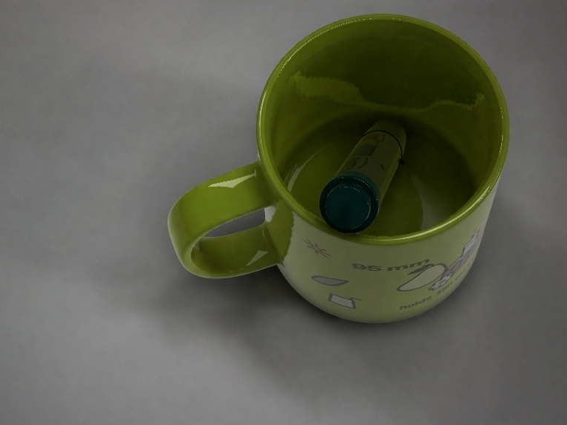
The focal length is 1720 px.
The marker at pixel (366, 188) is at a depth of 0.560 m.
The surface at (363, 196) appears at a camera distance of 0.557 m.
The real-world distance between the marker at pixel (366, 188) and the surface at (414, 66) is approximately 0.082 m.
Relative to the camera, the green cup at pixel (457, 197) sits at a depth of 0.667 m.
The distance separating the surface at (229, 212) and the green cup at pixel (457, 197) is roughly 0.115 m.
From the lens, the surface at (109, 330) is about 0.660 m away.
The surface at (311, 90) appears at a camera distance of 0.631 m.
